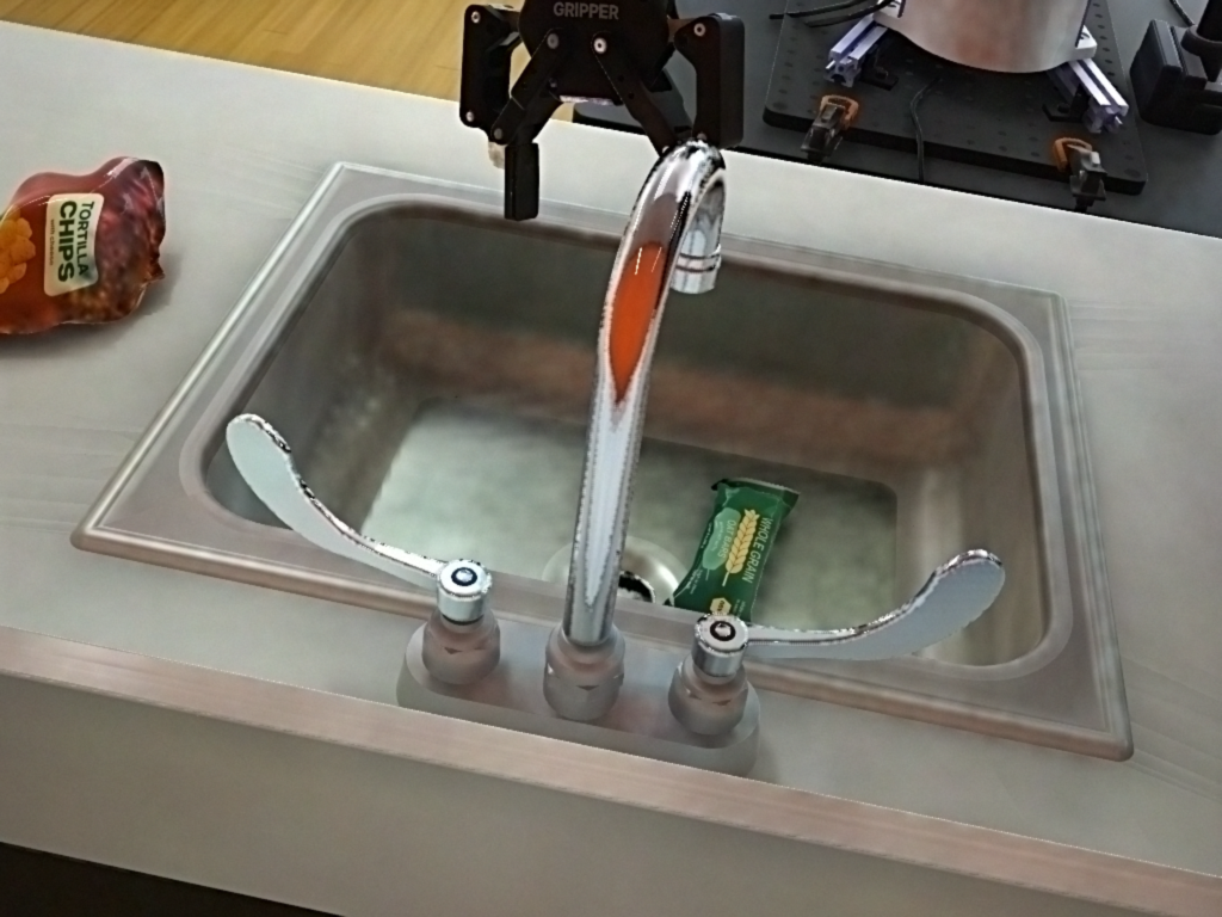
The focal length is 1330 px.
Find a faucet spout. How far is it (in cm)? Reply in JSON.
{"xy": [655, 246], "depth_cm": 41.2}
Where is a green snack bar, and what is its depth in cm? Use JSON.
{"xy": [738, 572], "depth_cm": 75.2}
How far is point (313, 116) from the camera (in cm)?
91.8
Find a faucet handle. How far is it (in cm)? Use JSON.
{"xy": [954, 590], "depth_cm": 50.4}
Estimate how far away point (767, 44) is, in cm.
116.8
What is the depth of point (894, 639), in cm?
52.0
